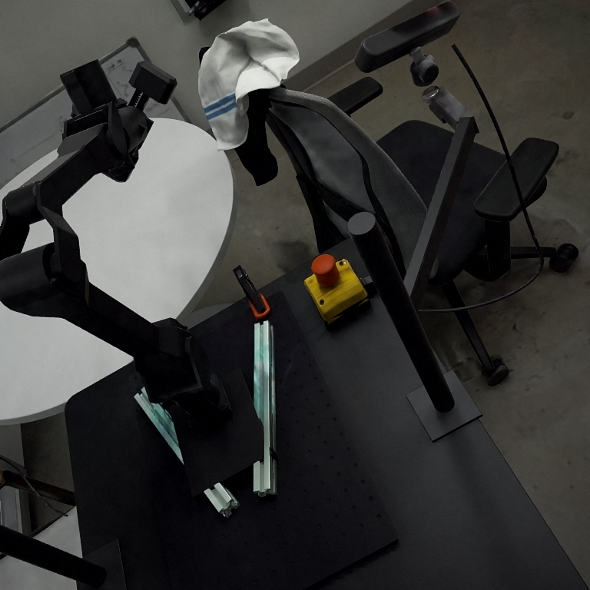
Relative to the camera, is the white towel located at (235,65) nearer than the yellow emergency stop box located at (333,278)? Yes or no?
No.
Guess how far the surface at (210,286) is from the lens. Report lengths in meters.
2.38
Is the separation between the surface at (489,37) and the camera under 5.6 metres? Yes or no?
Yes.
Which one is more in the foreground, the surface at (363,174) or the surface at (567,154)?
surface at (363,174)
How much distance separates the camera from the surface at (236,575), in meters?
0.85
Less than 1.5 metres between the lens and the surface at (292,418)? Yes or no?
Yes.
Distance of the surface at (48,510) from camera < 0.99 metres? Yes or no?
No.
